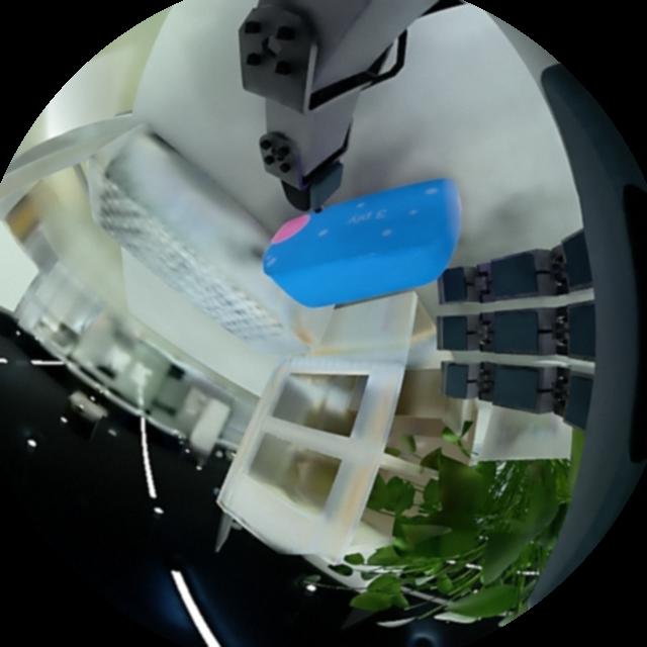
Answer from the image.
- estimated depth of the point at (562, 374): 82 mm
- the blue tissue pack at (322, 271) distance from lens: 125 mm
- d(the potted plant at (429, 543), the white rectangular box at (187, 233)): 325 mm
- distance camera to the potted plant at (429, 543): 133 mm
- the white rectangular box at (187, 233) z-depth: 158 mm
- which nearer the point at (361, 65) or the point at (501, 423): the point at (361, 65)
